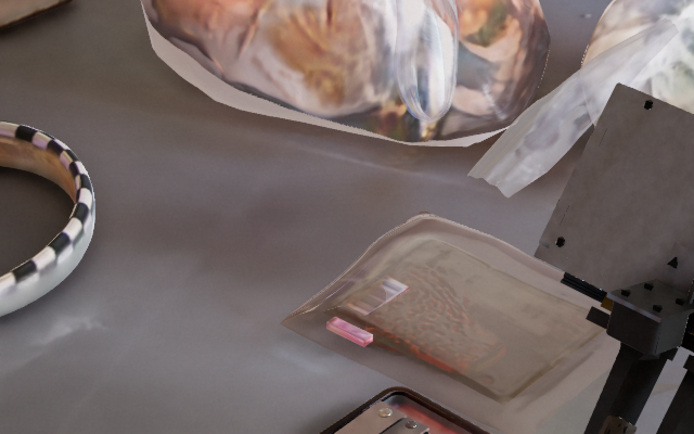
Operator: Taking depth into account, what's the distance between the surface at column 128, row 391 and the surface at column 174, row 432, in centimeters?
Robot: Best guess: 4 centimeters.
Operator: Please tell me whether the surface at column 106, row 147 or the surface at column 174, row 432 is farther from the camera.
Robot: That would be the surface at column 106, row 147.
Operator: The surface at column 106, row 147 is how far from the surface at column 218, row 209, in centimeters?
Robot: I'd say 9 centimeters.
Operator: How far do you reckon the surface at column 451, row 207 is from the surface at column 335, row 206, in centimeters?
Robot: Straight line: 6 centimeters.
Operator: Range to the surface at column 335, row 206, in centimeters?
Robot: That's 139 centimeters.
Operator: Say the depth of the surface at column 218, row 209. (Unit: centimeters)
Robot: Looks like 139 centimeters.
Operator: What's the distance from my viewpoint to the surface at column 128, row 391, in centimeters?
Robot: Looks like 126 centimeters.
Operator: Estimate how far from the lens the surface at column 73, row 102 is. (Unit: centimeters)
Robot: Roughly 148 centimeters from the viewpoint.
